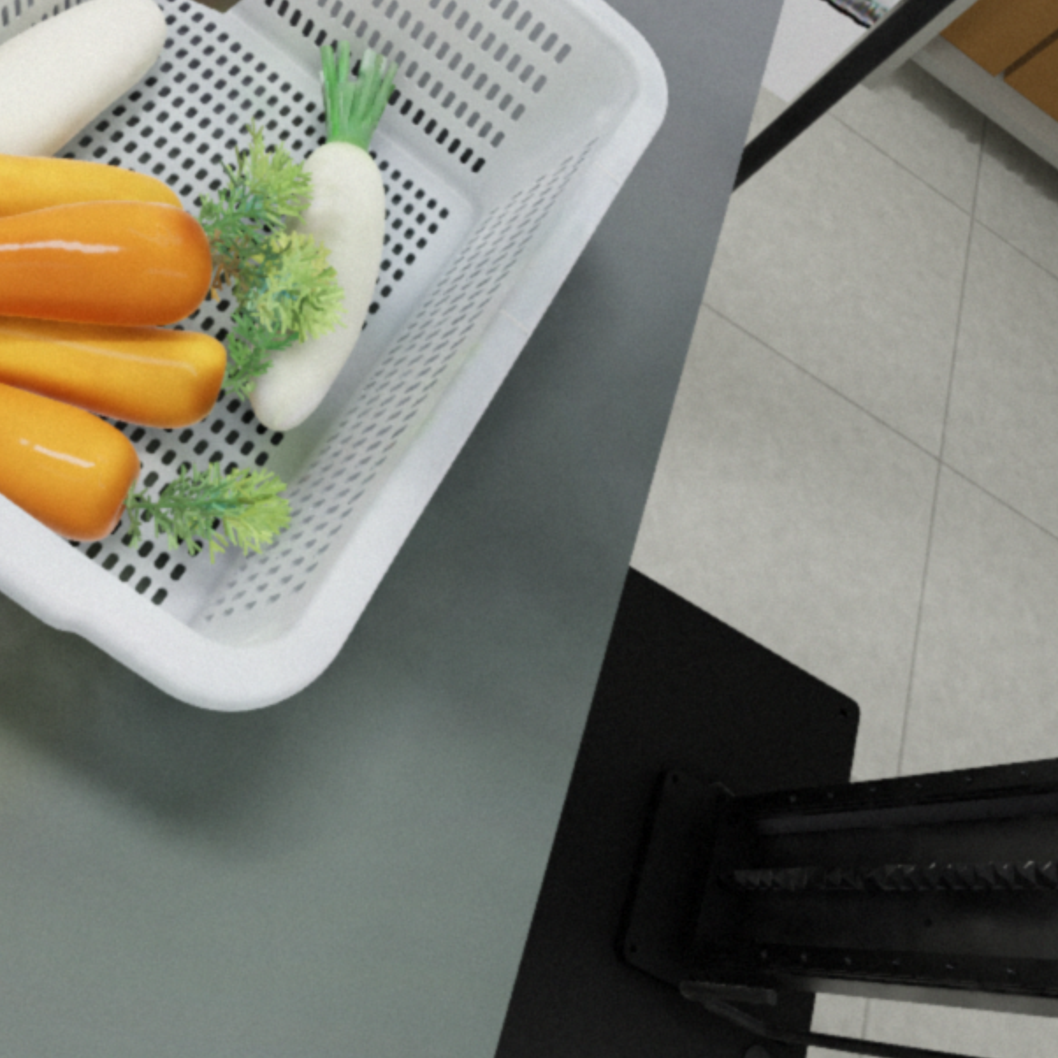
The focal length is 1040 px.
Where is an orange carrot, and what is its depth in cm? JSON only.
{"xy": [150, 278], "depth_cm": 35.4}
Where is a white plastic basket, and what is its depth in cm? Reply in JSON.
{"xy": [403, 373], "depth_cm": 39.9}
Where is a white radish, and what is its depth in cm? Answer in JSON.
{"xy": [28, 79], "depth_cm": 38.8}
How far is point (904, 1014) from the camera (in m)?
1.32
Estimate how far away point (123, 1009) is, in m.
0.33
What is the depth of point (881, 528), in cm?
162.0
